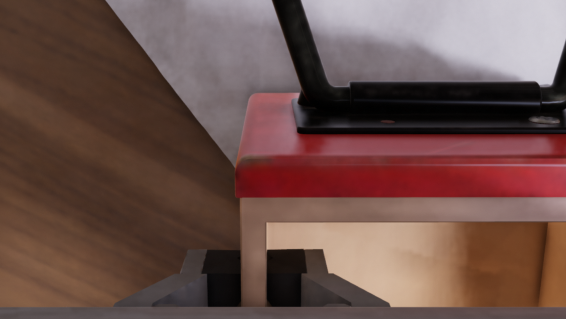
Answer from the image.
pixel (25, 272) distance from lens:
26 centimetres
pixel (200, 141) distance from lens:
25 centimetres
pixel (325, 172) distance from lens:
13 centimetres
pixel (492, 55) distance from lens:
24 centimetres
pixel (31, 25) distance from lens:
23 centimetres
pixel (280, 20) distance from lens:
17 centimetres
